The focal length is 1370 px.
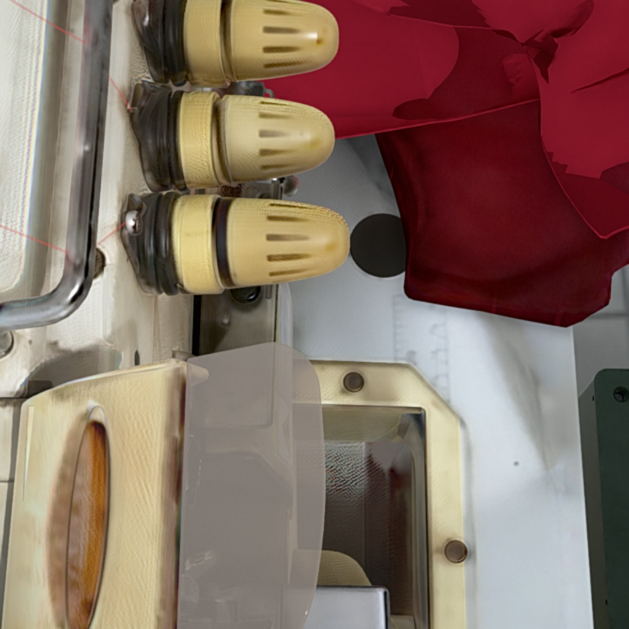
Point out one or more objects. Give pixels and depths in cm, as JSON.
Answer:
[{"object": "translucent sewing machine guard", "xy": [255, 464], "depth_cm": 24.9}]

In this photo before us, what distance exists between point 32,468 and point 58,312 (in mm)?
32

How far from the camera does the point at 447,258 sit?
487mm

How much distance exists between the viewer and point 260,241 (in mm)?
326

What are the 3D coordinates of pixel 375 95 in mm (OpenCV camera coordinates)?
(23, -84, 527)

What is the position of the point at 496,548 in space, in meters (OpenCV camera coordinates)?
(0.065, 0.084, 0.493)

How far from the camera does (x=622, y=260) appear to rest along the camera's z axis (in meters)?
0.509

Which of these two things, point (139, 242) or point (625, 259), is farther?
point (625, 259)

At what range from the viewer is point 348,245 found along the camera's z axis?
332 mm

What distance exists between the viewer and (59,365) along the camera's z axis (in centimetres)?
30.6

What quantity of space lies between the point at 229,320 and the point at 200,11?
8.7 cm

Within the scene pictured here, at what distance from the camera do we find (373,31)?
0.528m

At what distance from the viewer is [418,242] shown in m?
0.486

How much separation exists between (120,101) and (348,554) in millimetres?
260

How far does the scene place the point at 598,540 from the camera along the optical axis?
1.033 meters

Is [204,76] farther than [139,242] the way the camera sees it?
Yes

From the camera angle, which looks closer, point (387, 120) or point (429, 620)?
point (429, 620)

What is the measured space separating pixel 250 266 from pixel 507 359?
0.688ft
